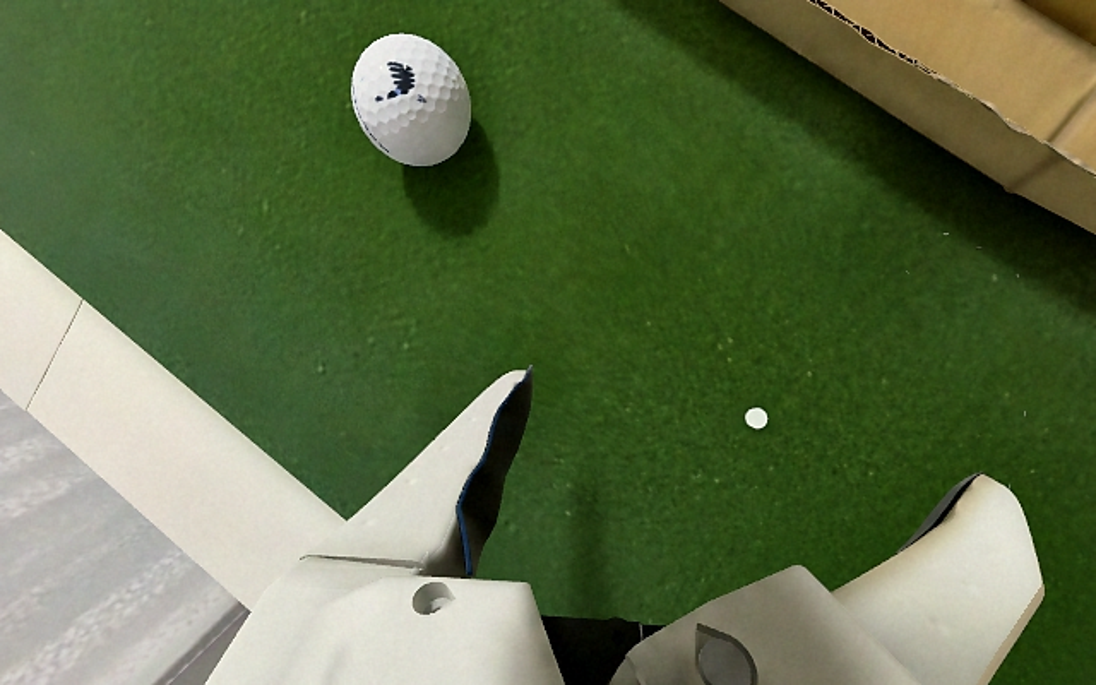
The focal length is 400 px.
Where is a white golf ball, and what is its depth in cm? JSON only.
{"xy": [427, 125], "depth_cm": 14.1}
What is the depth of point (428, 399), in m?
0.180
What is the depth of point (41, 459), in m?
0.494
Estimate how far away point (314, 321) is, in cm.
18.8
